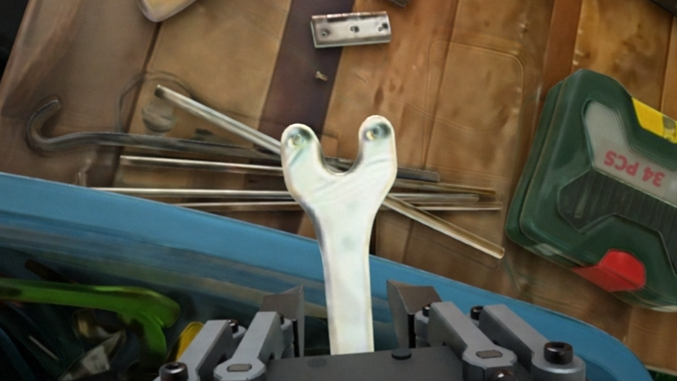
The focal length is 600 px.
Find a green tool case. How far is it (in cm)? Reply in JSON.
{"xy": [612, 196], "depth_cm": 47.3}
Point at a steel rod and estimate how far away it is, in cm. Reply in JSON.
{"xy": [256, 171], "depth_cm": 44.3}
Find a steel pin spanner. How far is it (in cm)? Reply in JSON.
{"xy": [349, 222], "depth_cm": 23.8}
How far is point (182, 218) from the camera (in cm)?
31.3
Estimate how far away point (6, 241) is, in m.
0.354
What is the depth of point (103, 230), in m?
0.305
